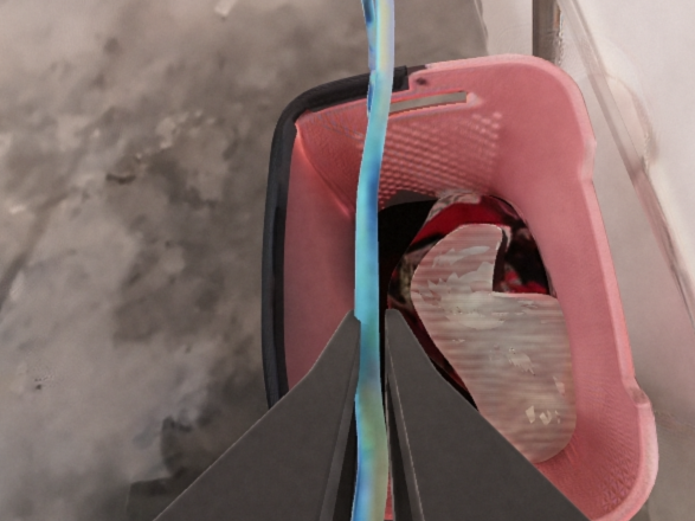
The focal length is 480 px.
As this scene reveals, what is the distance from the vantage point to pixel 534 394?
521 millimetres

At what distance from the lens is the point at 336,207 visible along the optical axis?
61.2 centimetres

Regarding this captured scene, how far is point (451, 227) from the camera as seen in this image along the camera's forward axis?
62.9cm

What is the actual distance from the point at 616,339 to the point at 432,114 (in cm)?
28.3

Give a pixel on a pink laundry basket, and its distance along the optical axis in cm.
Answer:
(482, 141), 55.2 cm

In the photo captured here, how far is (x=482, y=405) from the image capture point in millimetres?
539

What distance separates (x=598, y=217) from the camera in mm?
406

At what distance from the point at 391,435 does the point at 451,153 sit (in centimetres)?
51.9

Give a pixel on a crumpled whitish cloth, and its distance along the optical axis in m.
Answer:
(446,296), 0.567 m

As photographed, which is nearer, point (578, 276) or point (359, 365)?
point (359, 365)

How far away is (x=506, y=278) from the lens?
590 millimetres

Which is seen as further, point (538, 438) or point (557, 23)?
point (557, 23)

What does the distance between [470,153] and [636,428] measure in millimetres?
356

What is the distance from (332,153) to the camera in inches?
21.15

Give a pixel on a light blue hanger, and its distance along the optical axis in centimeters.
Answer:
(369, 446), 8.6 centimeters

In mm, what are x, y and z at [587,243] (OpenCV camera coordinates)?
(221, -16, 425)

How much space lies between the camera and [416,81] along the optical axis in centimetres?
44.5

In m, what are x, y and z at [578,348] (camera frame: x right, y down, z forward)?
(0.247, 0.095, 0.495)
